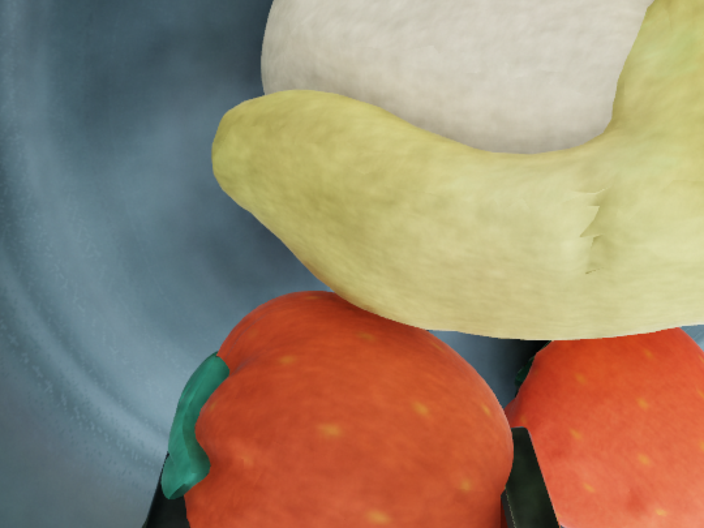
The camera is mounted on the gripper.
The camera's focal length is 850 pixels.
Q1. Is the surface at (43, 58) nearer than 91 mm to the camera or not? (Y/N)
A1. N

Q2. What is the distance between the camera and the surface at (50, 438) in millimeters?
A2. 160 mm

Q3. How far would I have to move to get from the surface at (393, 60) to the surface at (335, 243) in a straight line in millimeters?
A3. 23 mm

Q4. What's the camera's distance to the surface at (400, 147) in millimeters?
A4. 95 mm

